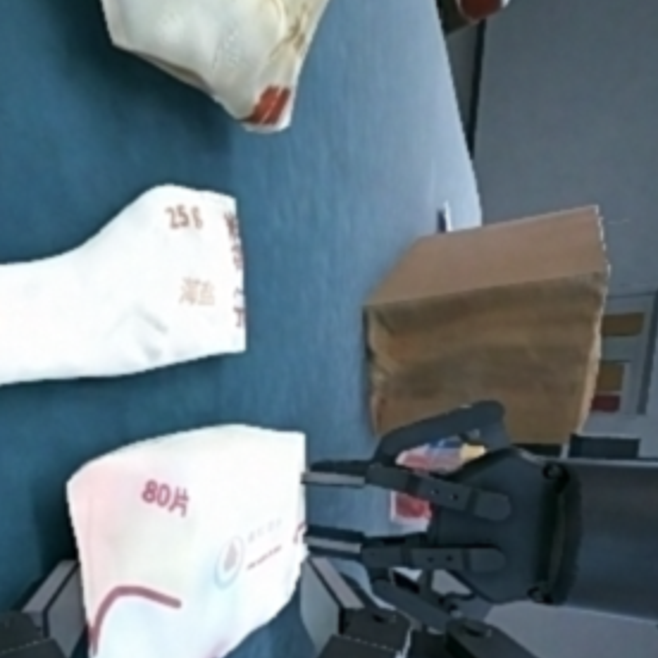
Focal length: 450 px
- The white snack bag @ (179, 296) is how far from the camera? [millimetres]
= 163
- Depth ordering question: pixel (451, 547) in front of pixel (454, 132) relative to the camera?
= yes
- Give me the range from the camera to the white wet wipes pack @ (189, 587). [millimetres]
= 133
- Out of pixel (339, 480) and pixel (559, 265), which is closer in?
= pixel (339, 480)
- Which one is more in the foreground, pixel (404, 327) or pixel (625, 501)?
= pixel (625, 501)
